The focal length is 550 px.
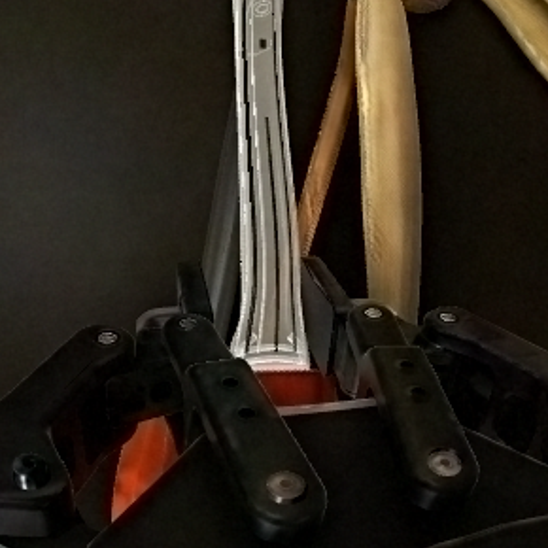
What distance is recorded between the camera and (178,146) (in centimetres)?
19.8

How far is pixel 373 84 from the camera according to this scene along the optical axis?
0.189 metres

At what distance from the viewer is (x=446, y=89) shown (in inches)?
8.37

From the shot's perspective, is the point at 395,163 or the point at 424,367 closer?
the point at 424,367

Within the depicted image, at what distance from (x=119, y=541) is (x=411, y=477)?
4.3cm

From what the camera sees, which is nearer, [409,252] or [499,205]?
[409,252]

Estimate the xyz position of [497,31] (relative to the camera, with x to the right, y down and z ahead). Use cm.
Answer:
(10.7, -10.3, 22.1)

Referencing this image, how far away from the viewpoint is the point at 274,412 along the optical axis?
0.303ft

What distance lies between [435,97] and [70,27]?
0.156m

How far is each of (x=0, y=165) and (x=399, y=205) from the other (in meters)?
0.149

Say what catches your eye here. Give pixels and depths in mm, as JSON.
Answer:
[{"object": "wooden utensil", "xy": [384, 127], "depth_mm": 186}, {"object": "red kitchen utensil", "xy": [256, 46], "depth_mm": 184}]

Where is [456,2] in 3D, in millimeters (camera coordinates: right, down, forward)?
(89, -117, 223)

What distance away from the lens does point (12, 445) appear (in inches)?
3.20

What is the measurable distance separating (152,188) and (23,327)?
0.069m

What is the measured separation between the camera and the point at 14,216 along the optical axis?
0.188 metres

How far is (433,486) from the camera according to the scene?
0.254ft

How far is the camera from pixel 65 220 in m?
0.189
